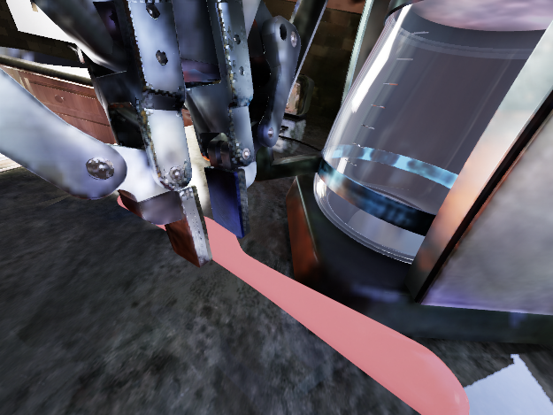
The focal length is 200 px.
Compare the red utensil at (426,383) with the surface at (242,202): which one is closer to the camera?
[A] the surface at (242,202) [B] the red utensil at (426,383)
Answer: B
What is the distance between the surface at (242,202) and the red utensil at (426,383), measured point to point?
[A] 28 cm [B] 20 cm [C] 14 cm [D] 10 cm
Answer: D
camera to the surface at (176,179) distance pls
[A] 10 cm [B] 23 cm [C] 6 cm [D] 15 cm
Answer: C
